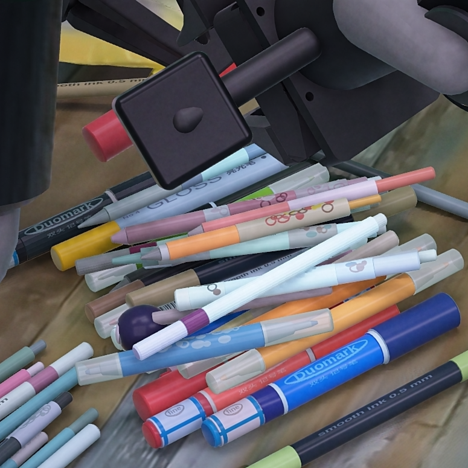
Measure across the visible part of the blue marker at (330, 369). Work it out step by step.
Actual size ~ 1.6 cm
Edges: (323, 356), (338, 385)
Size in the image = sqrt((338 - 323)**2 + (385 - 356)**2) = 33 px
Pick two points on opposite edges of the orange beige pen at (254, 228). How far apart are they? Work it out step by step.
Actual size ~ 13.0 cm
Edges: (140, 258), (380, 197)
Size in the image = sqrt((380 - 140)**2 + (258 - 197)**2) = 248 px
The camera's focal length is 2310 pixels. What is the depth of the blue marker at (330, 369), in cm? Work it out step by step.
Depth = focal length * actual size / size in the image = 2310 * 1.6 / 33 = 112.0 cm
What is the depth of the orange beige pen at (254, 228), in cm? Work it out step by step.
Depth = focal length * actual size / size in the image = 2310 * 13.0 / 248 = 121.1 cm
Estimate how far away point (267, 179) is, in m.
1.285
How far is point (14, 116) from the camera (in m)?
0.631
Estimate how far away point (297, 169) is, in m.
1.291
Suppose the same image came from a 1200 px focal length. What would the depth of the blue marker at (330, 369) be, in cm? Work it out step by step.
Depth = focal length * actual size / size in the image = 1200 * 1.6 / 33 = 58.2 cm
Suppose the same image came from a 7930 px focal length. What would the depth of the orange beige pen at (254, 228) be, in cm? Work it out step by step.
Depth = focal length * actual size / size in the image = 7930 * 13.0 / 248 = 415.7 cm
